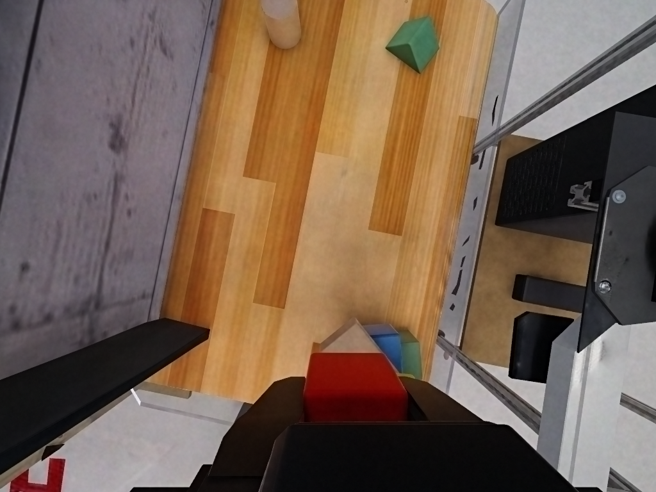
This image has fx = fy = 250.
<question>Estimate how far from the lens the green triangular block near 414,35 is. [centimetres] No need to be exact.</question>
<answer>~20 centimetres</answer>
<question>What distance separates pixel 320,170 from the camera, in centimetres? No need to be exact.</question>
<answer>~22 centimetres</answer>
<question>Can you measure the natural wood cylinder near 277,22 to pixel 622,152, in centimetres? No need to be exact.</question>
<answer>~29 centimetres</answer>
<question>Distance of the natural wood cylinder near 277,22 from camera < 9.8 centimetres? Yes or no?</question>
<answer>no</answer>
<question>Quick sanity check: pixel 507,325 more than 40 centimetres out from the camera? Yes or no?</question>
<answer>yes</answer>
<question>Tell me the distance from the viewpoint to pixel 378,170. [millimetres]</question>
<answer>~224 millimetres</answer>
